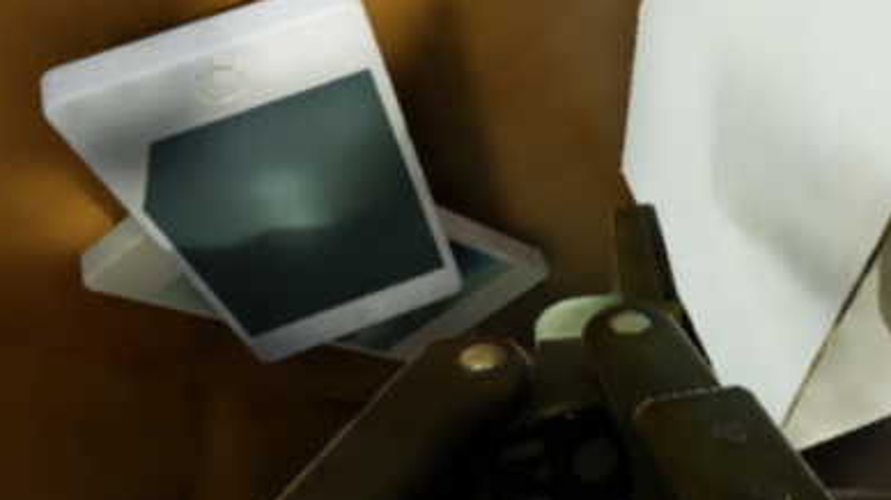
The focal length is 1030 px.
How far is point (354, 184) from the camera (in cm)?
20.4
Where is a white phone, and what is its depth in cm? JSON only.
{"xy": [214, 118], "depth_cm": 17.4}
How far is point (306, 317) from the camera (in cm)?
24.0
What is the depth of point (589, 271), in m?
0.312
